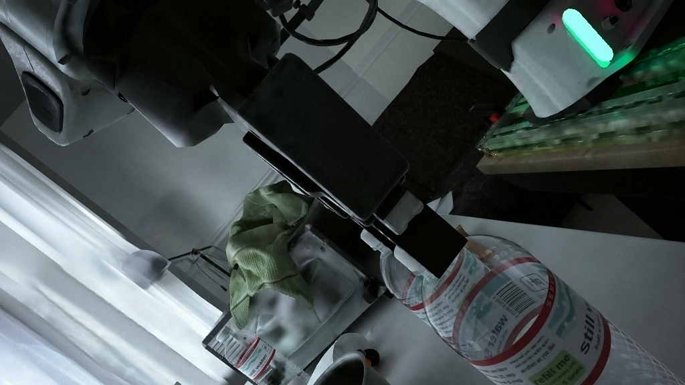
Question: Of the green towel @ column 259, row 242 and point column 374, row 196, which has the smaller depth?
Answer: point column 374, row 196

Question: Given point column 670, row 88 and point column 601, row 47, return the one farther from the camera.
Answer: point column 601, row 47

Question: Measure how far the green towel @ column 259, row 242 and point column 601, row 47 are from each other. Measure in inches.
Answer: 22.5

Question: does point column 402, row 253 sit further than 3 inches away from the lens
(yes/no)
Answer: Yes

